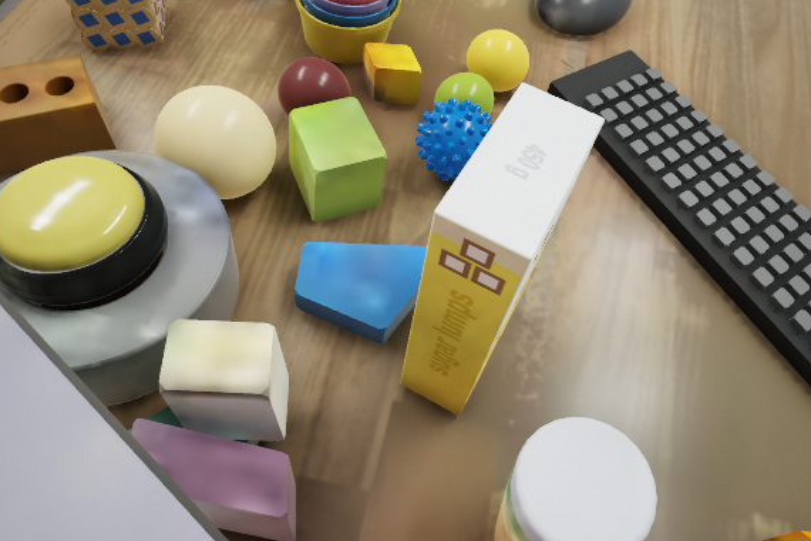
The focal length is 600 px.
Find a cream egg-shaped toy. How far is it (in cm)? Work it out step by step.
Location: (195, 127)
Edge pixels: (194, 172), (247, 96)
Apparent size = √((247 − 194)² + (172 − 96)²) = 93 px
Real size ≈ 5.8 cm
Depth = focal length × real size ÷ apparent size = 600 × 5.8 ÷ 93 = 37.4 cm
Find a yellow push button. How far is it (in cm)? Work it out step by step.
Location: (84, 234)
Edge pixels: (78, 156), (78, 304)
Apparent size = 304 − 156 = 148 px
Real size ≈ 7.7 cm
Depth = focal length × real size ÷ apparent size = 600 × 7.7 ÷ 148 = 31.2 cm
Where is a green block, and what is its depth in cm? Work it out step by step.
Location: (330, 140)
Edge pixels: (322, 102), (352, 213)
Apparent size = √((352 − 322)² + (213 − 102)²) = 115 px
Real size ≈ 7.6 cm
Depth = focal length × real size ÷ apparent size = 600 × 7.6 ÷ 115 = 39.7 cm
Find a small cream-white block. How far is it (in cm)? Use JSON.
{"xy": [241, 377], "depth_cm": 27.2}
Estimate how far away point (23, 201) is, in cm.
29.3
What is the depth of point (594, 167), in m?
0.473
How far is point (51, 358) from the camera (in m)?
0.215
